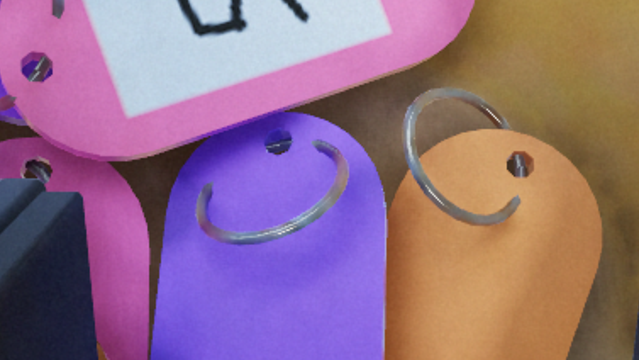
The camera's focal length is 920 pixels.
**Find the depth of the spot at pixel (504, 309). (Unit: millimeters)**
about 90 mm

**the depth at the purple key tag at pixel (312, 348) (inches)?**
about 3.2 in

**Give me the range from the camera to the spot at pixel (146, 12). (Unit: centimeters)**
about 8.7 cm

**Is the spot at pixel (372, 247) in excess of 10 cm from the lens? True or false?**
false

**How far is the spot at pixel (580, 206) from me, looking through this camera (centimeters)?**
about 9.3 cm

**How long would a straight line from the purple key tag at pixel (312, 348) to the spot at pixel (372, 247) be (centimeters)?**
about 1.1 cm

